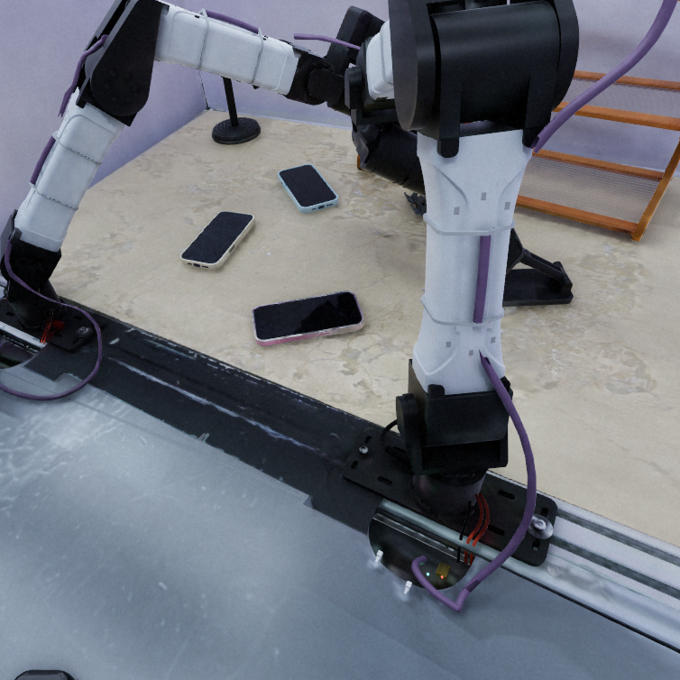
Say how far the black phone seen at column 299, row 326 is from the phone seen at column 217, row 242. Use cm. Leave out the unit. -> 25.5
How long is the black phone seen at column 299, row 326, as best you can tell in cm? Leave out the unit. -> 15.0
